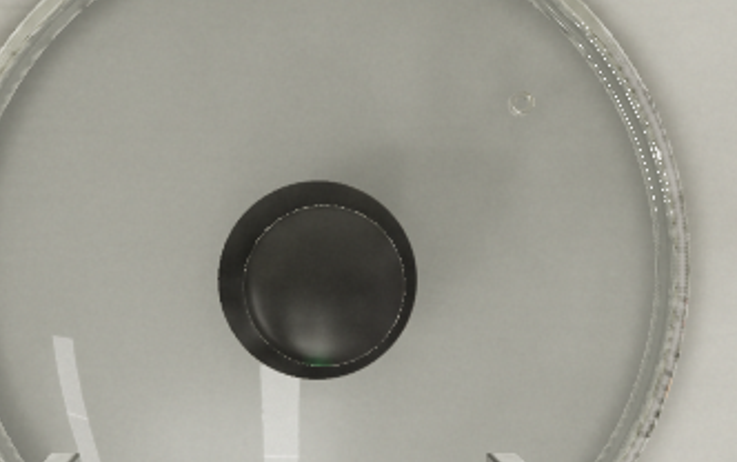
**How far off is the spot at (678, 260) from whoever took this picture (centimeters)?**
28.6 centimeters

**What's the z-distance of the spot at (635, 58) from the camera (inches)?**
11.6 inches

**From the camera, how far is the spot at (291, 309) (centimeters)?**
22.1 centimeters

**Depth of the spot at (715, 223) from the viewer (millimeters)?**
299 millimeters

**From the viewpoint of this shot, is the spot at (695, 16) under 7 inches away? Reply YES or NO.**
NO

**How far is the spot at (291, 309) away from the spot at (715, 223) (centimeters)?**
15.7 centimeters

